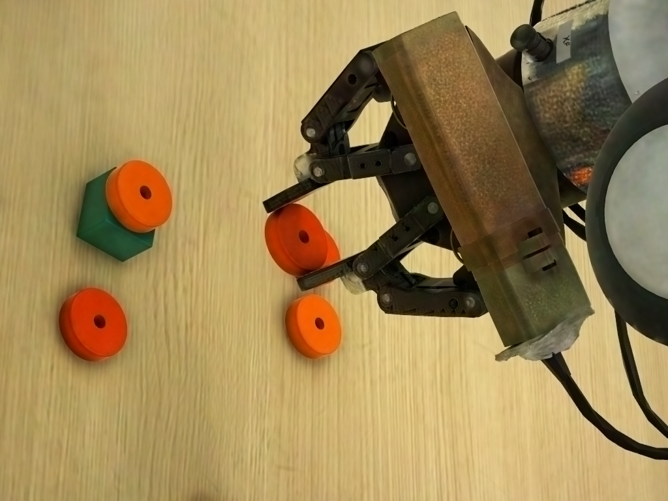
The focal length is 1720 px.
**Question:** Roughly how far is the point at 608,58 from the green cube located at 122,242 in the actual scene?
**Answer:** 29.3 centimeters.

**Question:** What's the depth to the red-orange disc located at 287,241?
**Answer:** 85.9 centimeters.

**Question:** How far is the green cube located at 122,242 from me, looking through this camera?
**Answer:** 88.2 centimeters.

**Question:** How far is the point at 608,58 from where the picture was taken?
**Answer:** 70.4 centimeters.

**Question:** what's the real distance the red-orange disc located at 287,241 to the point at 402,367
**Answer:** 20.4 centimeters.

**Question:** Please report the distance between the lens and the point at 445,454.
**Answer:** 103.9 centimeters.

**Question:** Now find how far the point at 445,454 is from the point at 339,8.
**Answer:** 29.7 centimeters.

